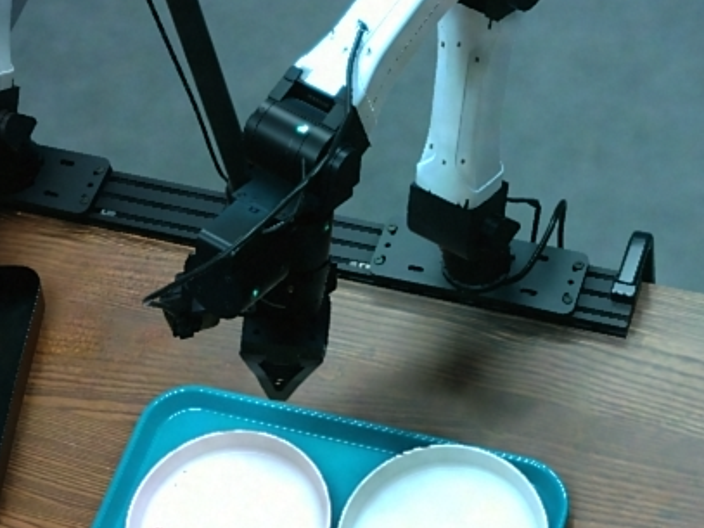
1. Camera-to-surface at <26, 45> range?
About 3.08 m
2. Is the surface at <635, 288> located more distant from the camera compared to the surface at <530, 125>? True or false?
False
3. Need depth of the surface at <253, 385> from the camera.
About 1.79 m
4. Which of the surface at <28, 96> or the surface at <485, 312> is the shorter distance from the camera?
The surface at <485, 312>
5. How far off is the surface at <672, 478> from whoever took this picture?
About 1.67 m
6. Measure how far the surface at <253, 385> and the surface at <672, 478> are from each other.
About 0.40 m
